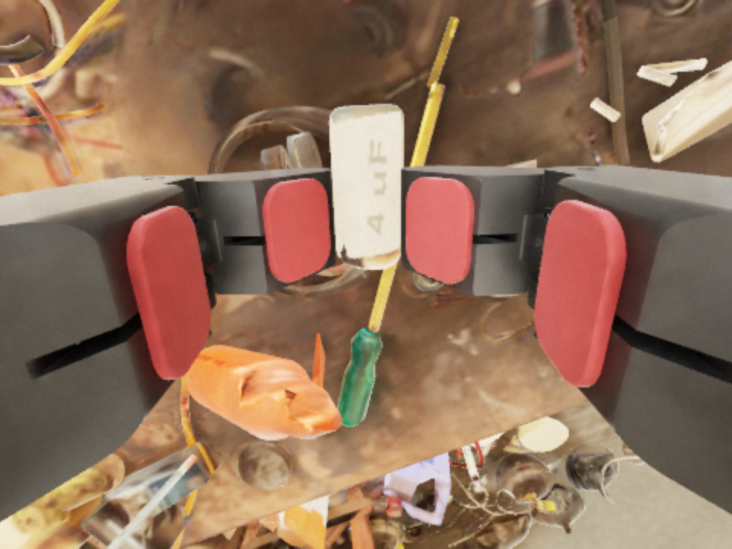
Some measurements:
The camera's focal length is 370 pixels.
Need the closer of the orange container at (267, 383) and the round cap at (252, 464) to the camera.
the orange container

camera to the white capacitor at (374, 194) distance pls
0.136 metres

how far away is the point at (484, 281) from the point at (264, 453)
0.285 metres

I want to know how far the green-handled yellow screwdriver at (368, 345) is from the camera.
0.266 metres

